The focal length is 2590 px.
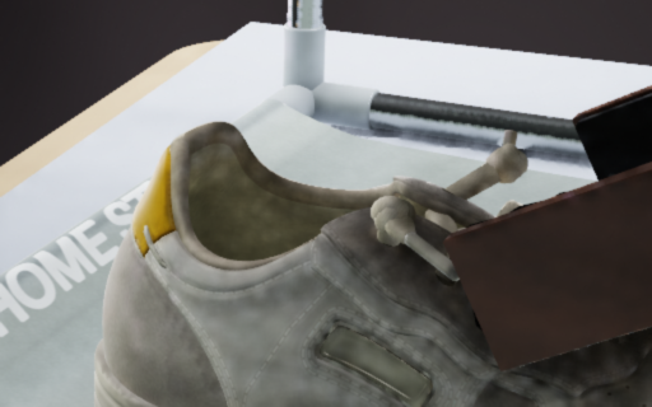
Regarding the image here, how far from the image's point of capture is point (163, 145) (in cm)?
77.3

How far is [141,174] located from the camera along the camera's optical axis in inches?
29.38

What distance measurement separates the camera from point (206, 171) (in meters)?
0.549

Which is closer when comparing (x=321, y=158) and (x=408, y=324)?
(x=408, y=324)

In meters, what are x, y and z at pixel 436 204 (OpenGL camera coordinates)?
(0.022, 0.000, -0.525)

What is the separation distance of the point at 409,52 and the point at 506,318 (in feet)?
1.362

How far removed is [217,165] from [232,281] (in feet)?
0.146

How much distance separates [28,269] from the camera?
0.636 meters

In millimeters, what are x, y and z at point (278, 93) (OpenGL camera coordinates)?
(-14, 33, -785)

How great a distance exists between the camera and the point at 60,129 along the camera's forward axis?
851mm

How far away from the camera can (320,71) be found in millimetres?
794

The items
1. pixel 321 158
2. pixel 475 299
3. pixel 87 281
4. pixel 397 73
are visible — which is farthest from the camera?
pixel 397 73

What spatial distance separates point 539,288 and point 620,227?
0.021 metres

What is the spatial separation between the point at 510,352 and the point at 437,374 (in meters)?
0.031

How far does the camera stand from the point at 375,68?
860mm

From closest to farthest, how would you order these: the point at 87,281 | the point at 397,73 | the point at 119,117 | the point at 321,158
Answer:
1. the point at 87,281
2. the point at 321,158
3. the point at 119,117
4. the point at 397,73

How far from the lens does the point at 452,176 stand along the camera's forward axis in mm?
744

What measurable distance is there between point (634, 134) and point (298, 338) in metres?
0.086

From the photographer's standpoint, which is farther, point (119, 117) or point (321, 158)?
point (119, 117)

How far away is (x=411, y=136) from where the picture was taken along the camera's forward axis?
789 millimetres

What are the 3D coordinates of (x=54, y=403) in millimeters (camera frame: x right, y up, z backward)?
(-61, -45, -578)

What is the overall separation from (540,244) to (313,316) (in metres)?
0.062

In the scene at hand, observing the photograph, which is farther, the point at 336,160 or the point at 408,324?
the point at 336,160
